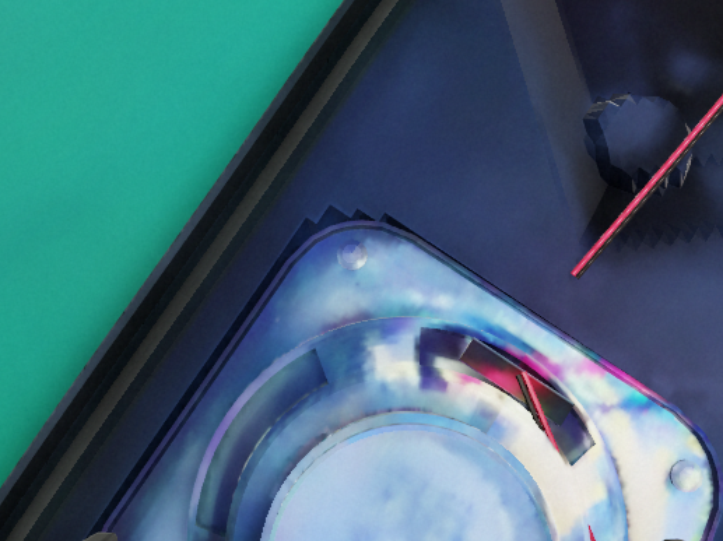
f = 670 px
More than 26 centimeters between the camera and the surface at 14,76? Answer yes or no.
no

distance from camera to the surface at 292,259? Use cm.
about 13.9 centimeters

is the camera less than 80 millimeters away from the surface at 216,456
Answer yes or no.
no

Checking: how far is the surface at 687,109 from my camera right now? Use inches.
about 6.3 inches

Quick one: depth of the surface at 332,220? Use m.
about 0.145 meters

